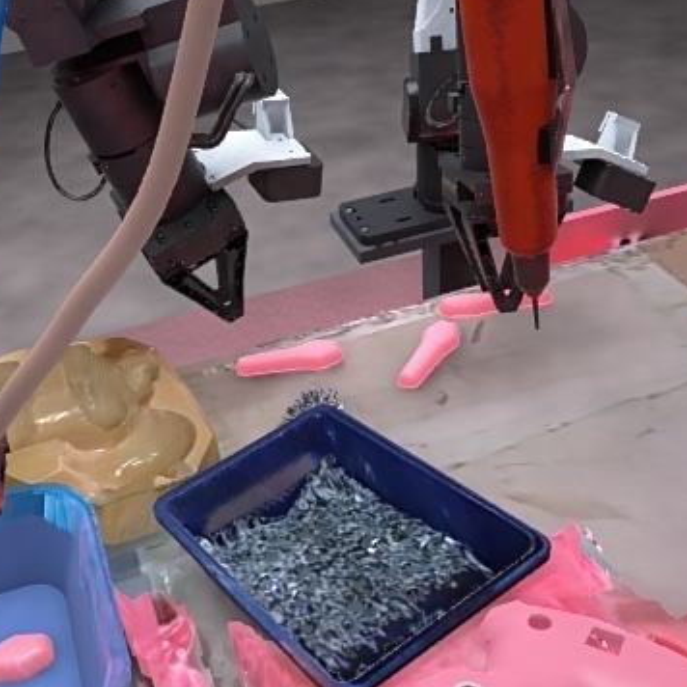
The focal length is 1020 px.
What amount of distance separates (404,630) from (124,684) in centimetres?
15.2

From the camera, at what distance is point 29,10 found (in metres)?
0.566

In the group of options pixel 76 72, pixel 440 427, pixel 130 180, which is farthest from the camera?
pixel 440 427

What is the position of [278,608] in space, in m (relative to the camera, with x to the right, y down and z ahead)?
(-0.036, 0.150, 0.563)

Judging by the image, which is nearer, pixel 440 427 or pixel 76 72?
pixel 76 72

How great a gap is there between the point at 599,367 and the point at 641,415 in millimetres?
61

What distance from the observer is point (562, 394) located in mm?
734

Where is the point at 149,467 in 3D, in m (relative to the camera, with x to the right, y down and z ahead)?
(-0.130, 0.084, 0.674)

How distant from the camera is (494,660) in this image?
1.562ft

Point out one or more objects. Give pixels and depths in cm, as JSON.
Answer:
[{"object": "dark blue screw box", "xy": [251, 483], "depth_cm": 62.4}]

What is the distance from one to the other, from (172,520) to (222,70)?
0.256 m

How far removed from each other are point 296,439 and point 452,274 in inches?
14.80

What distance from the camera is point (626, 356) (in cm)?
76.6

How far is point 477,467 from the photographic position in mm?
677

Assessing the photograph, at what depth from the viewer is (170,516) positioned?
0.580 metres

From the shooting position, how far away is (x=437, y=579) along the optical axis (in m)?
0.564

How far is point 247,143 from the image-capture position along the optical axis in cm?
68.7
